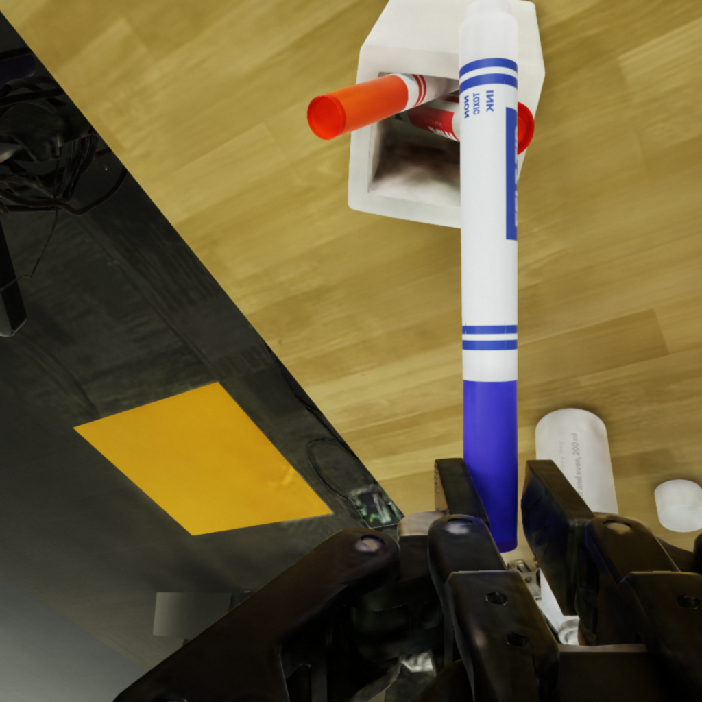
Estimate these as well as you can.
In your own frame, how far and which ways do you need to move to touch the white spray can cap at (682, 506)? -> right: 199 millimetres, down: 137 millimetres, forward: 273 millimetres
